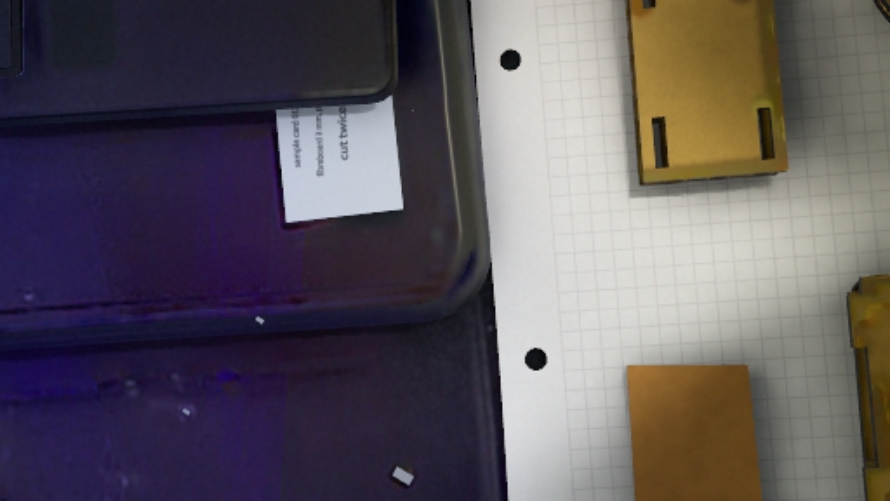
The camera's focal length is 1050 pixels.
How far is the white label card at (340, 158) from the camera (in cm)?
26.7
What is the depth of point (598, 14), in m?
0.281
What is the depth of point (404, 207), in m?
0.268
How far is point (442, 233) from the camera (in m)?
0.266
